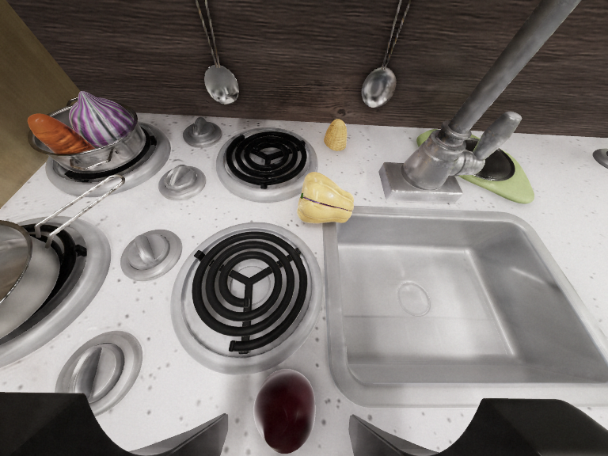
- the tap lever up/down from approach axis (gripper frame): Up: 0.19 m
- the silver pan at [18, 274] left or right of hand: Left
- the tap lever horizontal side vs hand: Right
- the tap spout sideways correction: Right: 0.16 m
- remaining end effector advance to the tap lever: 0.10 m
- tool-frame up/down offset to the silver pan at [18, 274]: Up: 0.07 m
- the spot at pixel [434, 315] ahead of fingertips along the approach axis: 0.12 m
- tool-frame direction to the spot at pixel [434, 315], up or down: Down
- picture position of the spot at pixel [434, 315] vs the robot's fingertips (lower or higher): Higher
